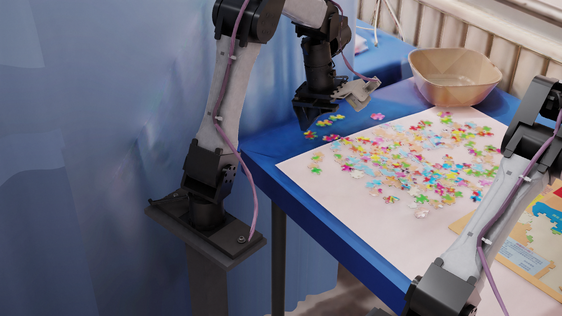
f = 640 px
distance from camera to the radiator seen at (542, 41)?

1.51 metres

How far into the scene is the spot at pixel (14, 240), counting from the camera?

1.26 metres

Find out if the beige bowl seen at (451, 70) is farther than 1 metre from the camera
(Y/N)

Y

